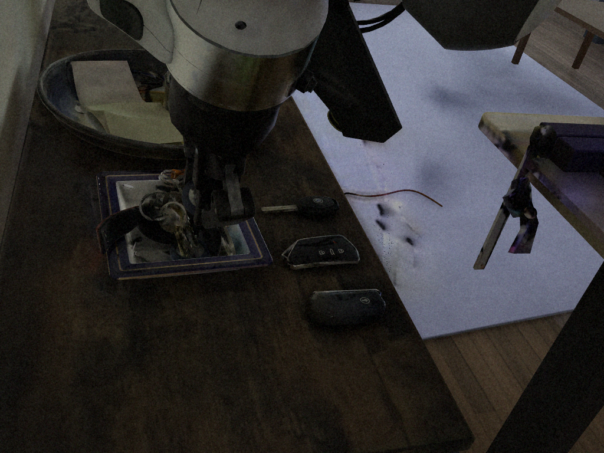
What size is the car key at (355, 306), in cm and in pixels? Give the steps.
Physical span: about 7.2 cm
Edges: (306, 308), (385, 306)
Apparent span = sqrt((385 - 306)^2 + (308 - 306)^2) = 79 px
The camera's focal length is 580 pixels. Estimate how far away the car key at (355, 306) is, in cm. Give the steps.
Depth = focal length * physical span / apparent span = 580 * 7.2 / 79 = 52.9 cm
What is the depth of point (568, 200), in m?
0.758
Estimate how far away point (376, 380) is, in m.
0.475
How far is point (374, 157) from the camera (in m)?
2.379
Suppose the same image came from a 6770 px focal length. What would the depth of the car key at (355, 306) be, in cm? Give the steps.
Depth = focal length * physical span / apparent span = 6770 * 7.2 / 79 = 617.0 cm
